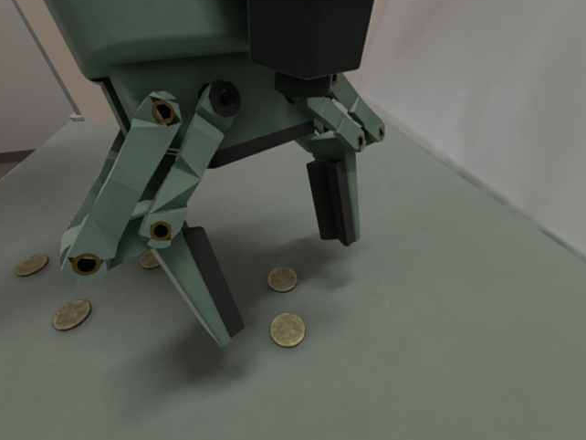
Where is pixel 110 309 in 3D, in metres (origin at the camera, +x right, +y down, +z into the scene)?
(-0.125, 0.061, 0.164)

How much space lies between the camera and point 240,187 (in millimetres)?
279

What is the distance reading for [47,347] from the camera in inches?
5.64

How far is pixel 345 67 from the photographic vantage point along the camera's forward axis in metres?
0.071

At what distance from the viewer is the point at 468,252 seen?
0.666ft

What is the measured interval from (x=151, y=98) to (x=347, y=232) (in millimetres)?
112

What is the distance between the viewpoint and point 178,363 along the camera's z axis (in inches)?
5.39

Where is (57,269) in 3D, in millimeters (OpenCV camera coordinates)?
(-187, 40, 190)

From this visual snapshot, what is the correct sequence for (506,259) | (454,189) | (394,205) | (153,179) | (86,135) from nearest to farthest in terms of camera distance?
(153,179), (506,259), (394,205), (454,189), (86,135)

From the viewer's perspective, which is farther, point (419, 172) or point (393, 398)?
point (419, 172)

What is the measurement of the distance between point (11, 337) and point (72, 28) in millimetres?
194

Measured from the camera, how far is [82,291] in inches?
6.86

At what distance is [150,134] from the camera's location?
0.069 m

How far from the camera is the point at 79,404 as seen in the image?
12.1cm

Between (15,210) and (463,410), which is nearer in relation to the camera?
(463,410)

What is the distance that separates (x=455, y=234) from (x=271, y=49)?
0.707ft

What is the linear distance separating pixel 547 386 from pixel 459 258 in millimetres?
87
